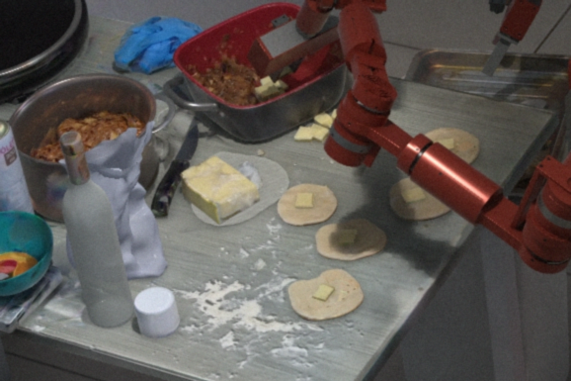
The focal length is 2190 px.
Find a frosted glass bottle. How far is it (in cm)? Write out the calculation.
Position in the image: (80, 202)
Edges: (71, 245), (117, 233)
Apparent size = sqrt((117 - 71)**2 + (245 - 233)**2) = 48 px
Real size ~ 6.8 cm
Distance from the camera = focal length * real size / apparent size = 2190 * 6.8 / 48 = 310.2 cm
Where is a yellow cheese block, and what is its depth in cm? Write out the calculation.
Position in the image: (241, 183)
Edges: (191, 208), (276, 162)
Apparent size = sqrt((276 - 191)**2 + (208 - 162)**2) = 97 px
Real size ~ 15.9 cm
Distance from the camera = focal length * real size / apparent size = 2190 * 15.9 / 97 = 359.0 cm
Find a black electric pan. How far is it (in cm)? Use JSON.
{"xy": [19, 81], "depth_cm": 367.7}
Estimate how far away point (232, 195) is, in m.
3.362
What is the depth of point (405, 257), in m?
3.251
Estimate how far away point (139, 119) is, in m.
3.512
